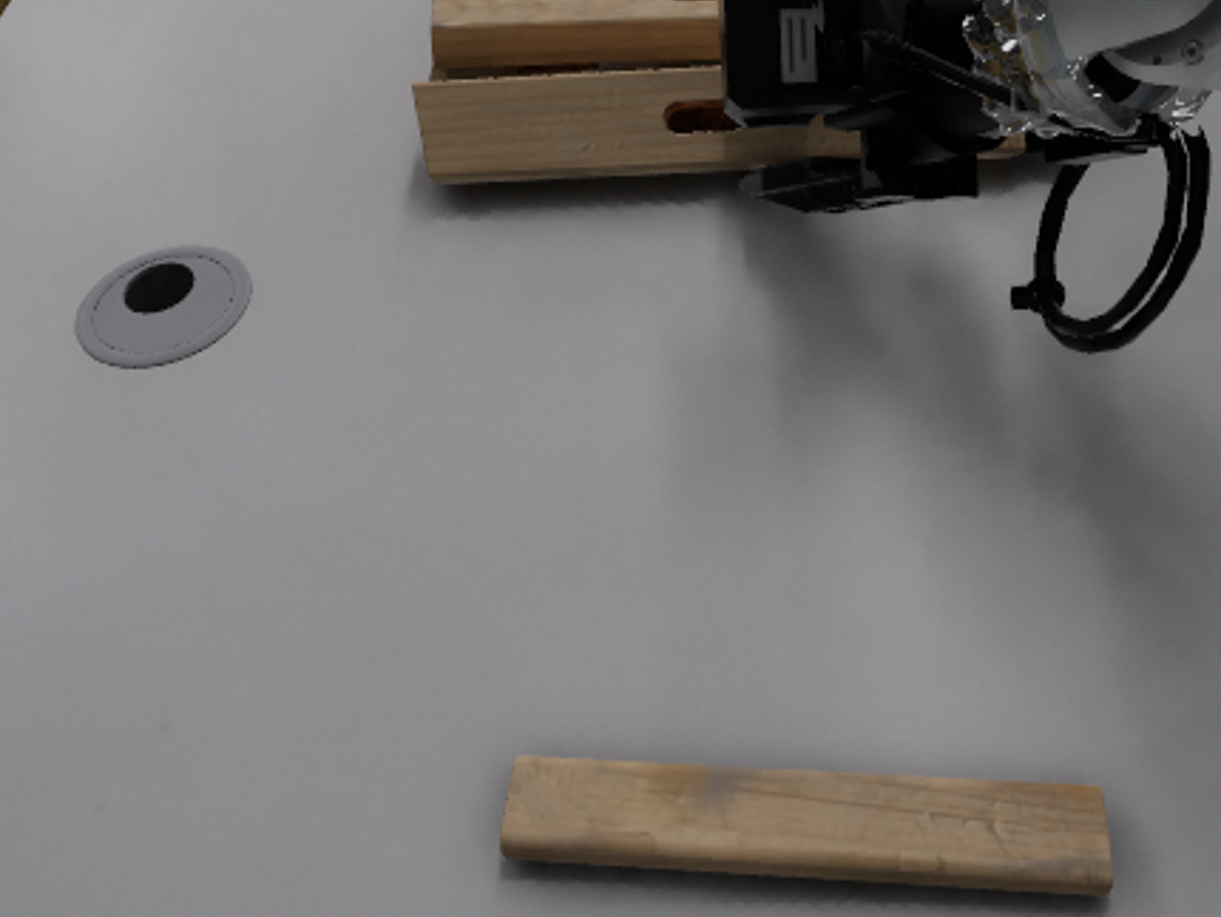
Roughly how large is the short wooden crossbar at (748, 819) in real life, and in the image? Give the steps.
True size: about 13.8 cm
Edges: (505, 805), (1109, 841)
Size in pixels = sqrt((1109 - 505)^2 + (841 - 805)^2) = 605 px
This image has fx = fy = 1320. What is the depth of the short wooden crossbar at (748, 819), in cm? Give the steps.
Depth = focal length * true size / size in pixels = 1320 * 13.8 / 605 = 30.1 cm
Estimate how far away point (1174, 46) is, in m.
0.29
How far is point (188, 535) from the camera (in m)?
0.39
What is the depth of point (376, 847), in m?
0.32
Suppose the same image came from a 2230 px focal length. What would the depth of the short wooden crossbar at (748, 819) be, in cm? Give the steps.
Depth = focal length * true size / size in pixels = 2230 * 13.8 / 605 = 50.9 cm
